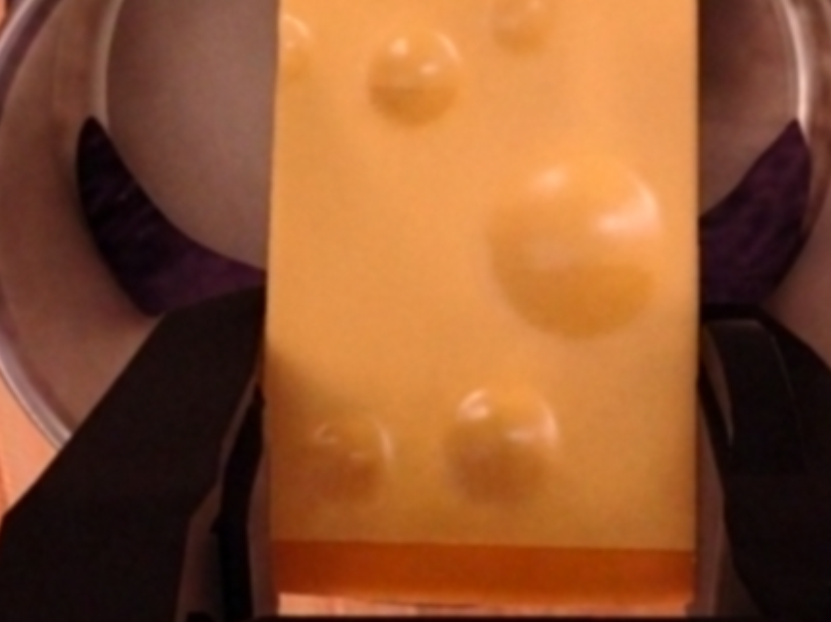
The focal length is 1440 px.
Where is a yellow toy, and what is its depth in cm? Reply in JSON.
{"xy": [455, 99], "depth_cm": 12.9}
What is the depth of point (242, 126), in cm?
17.2
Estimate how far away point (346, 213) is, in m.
0.13
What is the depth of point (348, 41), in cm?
13.0
